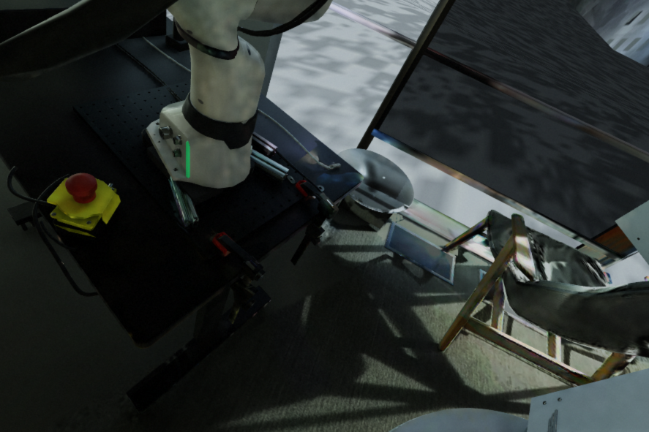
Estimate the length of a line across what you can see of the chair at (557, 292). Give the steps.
Actual size: about 64.6 cm
Opposite edges: (539, 366), (569, 246)
Size in pixels = sqrt((569 - 539)^2 + (366 - 246)^2) = 124 px
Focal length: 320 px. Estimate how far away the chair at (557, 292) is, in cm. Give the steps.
Depth = focal length * actual size / size in pixels = 320 * 64.6 / 124 = 166.7 cm
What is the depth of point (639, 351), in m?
1.243
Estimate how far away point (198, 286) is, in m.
0.506
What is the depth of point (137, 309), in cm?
45.8
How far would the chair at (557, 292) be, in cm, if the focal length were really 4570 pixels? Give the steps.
Depth = focal length * actual size / size in pixels = 4570 * 64.6 / 124 = 2380.8 cm
